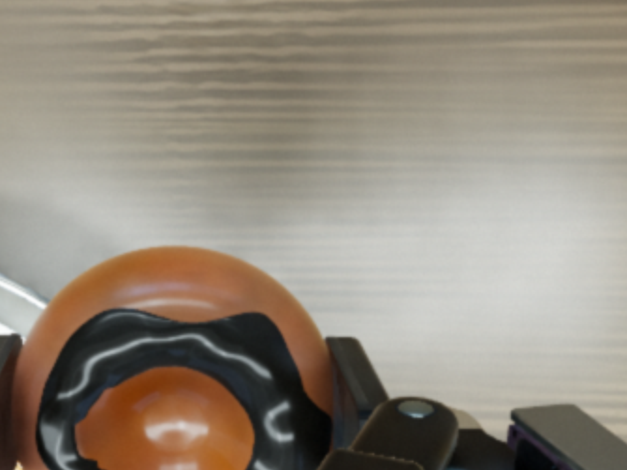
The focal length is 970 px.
Calculate the distance from pixel (58, 405) to pixel (386, 167).
A. 0.043 m
B. 0.109 m
C. 0.068 m
B
Calculate the distance from pixel (247, 281) to pixel (287, 68).
A. 0.052 m
B. 0.080 m
C. 0.191 m
D. 0.124 m
B
Calculate the distance from pixel (96, 332) to pixel (148, 165).
A. 0.132 m
B. 0.083 m
B
What depth would a depth sensor at the camera report for pixel (247, 281)?
A. 0.229 m
B. 0.116 m
C. 0.163 m
C
